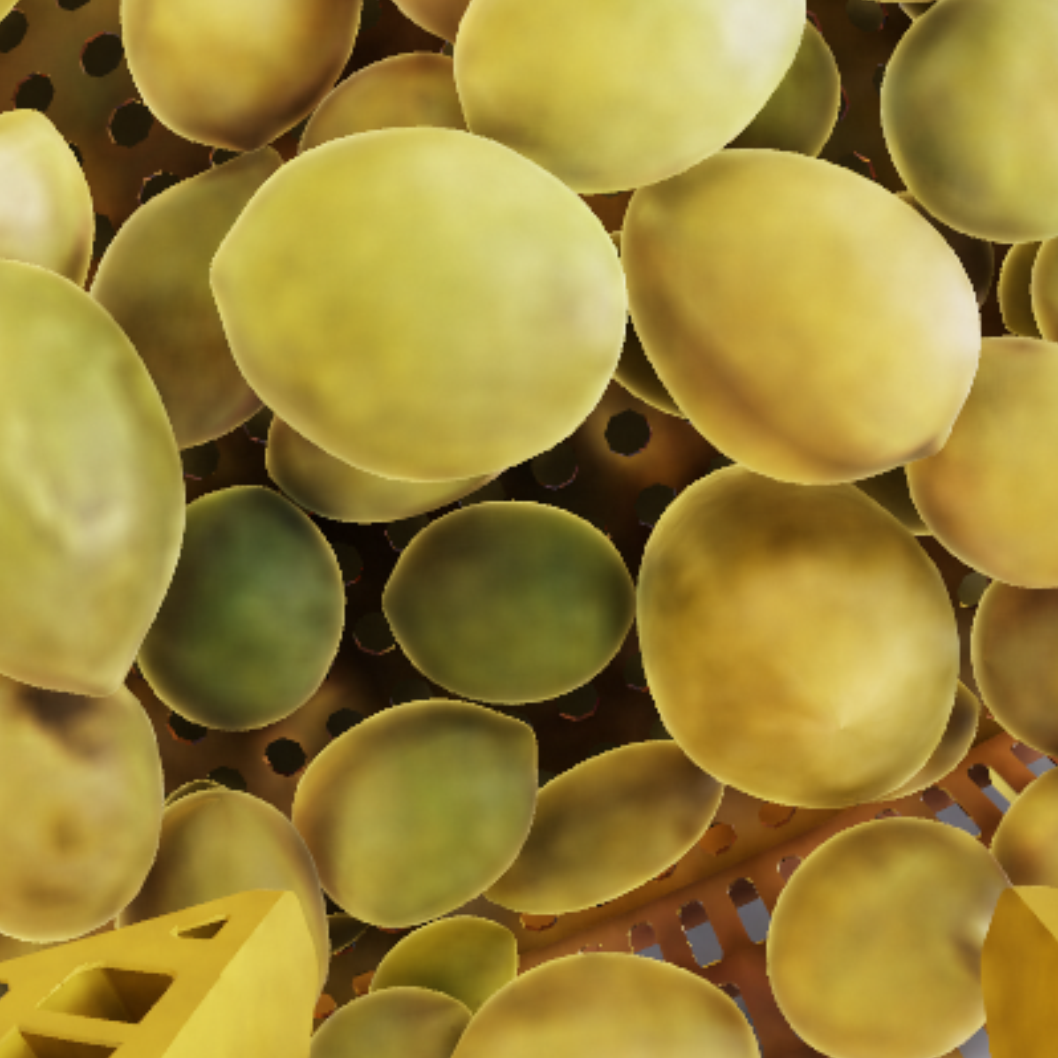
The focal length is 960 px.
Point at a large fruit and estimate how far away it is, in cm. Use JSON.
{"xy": [863, 656], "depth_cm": 16.9}
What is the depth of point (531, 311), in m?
0.11
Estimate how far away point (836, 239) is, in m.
0.13
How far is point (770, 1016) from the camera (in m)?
0.22
